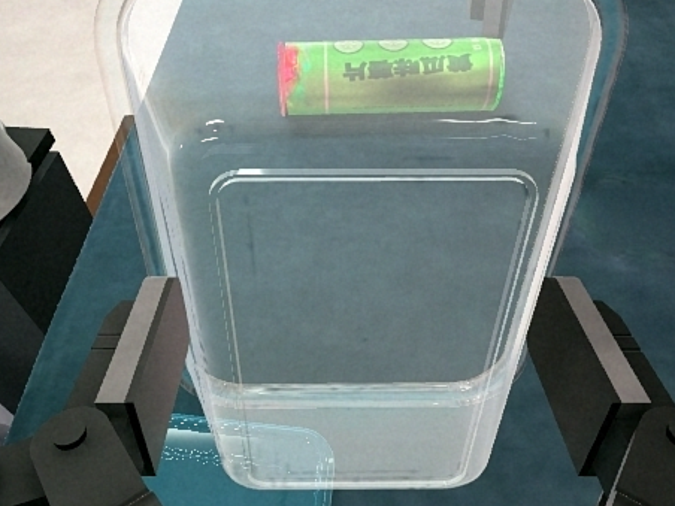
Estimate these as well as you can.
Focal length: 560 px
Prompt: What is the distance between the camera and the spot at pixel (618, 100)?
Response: 562 millimeters.

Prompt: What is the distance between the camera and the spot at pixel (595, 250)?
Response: 442 millimeters.

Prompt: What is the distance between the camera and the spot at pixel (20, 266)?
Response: 481 millimeters.

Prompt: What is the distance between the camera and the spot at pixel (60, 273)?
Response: 545 millimeters.

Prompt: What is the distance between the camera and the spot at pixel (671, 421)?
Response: 90 millimeters.

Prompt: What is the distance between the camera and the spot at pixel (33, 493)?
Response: 85 millimeters.

